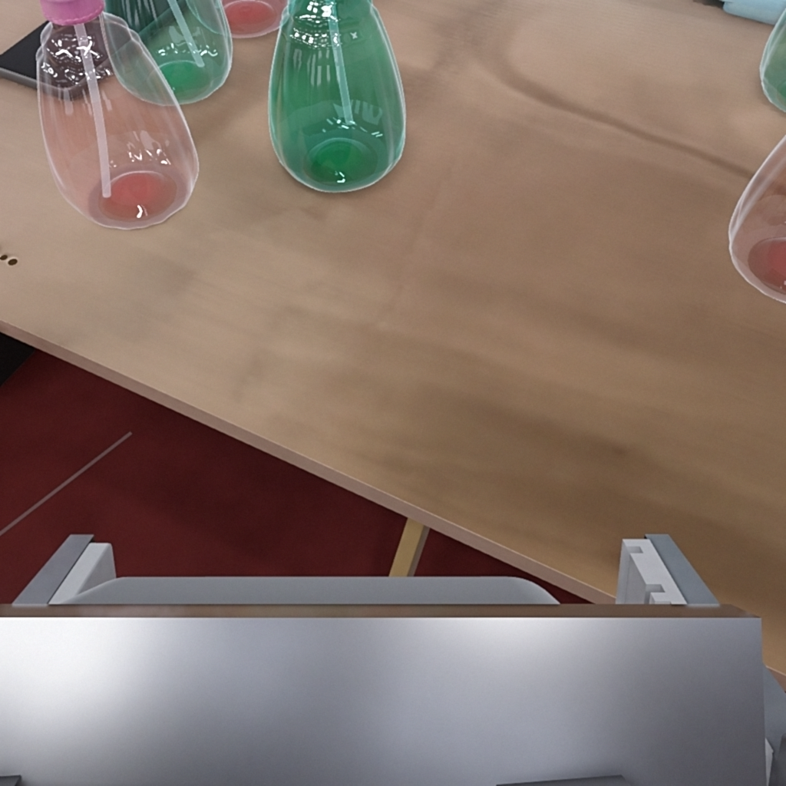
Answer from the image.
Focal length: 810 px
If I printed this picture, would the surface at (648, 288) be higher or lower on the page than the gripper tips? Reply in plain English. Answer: In the picture, the surface at (648, 288) appears higher than the gripper tips.
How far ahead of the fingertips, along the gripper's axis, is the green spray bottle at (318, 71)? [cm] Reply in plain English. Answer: The fingertips would come level with the green spray bottle at (318, 71) after a forward move of 38.6 cm.
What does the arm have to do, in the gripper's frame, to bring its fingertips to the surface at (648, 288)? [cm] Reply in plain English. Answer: The fingertips will meet the surface at (648, 288) after a gripper-frame move of 15.7 cm right, 3.8 cm down and 36.9 cm forward.
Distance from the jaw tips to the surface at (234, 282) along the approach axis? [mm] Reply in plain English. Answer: Projected onto the approach axis, the distance from the fingertips to the surface at (234, 282) comes to 374 mm.
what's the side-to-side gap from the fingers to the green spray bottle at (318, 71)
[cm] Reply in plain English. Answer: The side-to-side move that centers the gripper on the green spray bottle at (318, 71) is 3.9 cm left.
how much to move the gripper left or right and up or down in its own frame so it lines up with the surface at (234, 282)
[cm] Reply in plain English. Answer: To line the gripper up with the surface at (234, 282) in its own frame, it should move 9.2 cm left and 3.5 cm down.
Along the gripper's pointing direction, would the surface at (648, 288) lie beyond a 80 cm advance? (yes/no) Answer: No.
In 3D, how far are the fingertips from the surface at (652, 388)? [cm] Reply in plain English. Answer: The Euclidean distance from the gripper fingertips to the surface at (652, 388) is 35.1 cm.
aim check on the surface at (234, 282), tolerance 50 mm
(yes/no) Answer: No.
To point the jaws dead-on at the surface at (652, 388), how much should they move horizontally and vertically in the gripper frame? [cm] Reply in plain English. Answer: To center the surface at (652, 388) on the tool axis, the gripper moves 14.6 cm right and 8.0 cm down.
